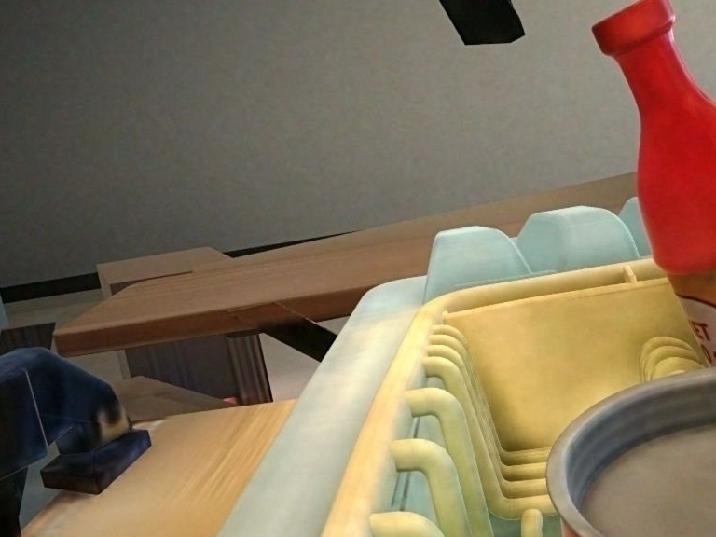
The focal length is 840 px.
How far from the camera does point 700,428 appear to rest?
0.14 m

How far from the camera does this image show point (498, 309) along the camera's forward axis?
0.23m

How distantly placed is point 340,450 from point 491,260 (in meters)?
0.11

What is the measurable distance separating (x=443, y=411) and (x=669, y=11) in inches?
3.79

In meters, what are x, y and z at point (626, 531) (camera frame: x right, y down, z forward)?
(0.039, 0.038, 0.120)

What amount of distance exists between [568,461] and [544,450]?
3.72 inches

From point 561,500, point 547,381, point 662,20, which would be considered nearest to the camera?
point 561,500

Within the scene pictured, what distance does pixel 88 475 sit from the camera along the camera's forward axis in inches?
15.15

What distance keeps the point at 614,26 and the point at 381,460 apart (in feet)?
0.33

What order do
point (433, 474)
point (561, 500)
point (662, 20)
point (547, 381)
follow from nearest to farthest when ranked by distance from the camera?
point (561, 500), point (433, 474), point (662, 20), point (547, 381)

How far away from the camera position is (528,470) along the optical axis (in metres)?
0.21

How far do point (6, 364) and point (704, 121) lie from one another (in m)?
0.28

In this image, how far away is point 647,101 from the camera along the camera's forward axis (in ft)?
0.58

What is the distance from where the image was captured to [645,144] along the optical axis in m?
0.18

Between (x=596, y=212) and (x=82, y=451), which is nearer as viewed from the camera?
(x=596, y=212)

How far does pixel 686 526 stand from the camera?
0.12 metres

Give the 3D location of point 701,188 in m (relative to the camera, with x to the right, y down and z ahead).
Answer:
(0.072, -0.017, 0.171)

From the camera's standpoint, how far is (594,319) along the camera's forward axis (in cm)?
22.5

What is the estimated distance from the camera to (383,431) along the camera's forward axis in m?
0.15

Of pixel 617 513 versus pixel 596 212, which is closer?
pixel 617 513

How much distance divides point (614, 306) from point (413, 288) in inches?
3.49

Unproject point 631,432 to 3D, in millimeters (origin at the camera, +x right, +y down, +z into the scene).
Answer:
(47, 28, 142)

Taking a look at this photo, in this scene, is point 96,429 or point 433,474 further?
point 96,429
